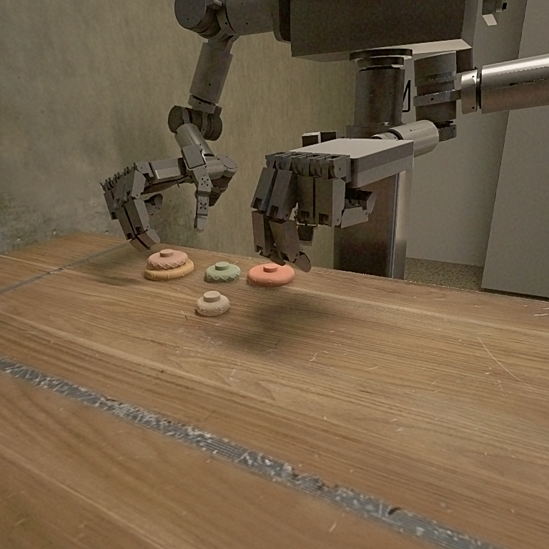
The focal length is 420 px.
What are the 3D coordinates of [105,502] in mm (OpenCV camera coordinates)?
(-137, 184, 336)

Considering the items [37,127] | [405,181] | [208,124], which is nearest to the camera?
[405,181]

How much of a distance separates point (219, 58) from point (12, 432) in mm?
953

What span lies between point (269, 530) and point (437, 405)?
21.6cm

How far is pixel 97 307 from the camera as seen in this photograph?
0.677m

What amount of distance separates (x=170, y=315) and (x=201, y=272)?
0.588 feet

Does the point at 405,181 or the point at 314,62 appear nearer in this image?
the point at 405,181

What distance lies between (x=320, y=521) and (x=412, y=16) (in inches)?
30.74

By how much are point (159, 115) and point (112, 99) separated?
18.6 cm

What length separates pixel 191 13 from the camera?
930 mm

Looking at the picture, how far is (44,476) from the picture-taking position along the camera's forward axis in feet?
1.190

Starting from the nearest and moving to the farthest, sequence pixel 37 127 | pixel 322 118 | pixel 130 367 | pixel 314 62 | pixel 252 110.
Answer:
pixel 130 367, pixel 37 127, pixel 252 110, pixel 314 62, pixel 322 118

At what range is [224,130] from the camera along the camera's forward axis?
5.410 feet

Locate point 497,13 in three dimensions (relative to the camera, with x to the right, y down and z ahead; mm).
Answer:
(407, -476, 758)

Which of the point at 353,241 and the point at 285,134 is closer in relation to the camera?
the point at 353,241

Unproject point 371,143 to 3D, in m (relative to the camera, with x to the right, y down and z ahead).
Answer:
(0.125, -0.169, 0.535)

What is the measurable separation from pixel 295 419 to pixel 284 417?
0.037 ft

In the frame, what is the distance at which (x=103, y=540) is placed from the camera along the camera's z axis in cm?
30.6

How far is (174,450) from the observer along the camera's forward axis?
385 mm

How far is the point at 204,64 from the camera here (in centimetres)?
105.6

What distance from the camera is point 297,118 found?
218.1 cm

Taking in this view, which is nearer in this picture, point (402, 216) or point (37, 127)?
point (402, 216)

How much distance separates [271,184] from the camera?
507mm
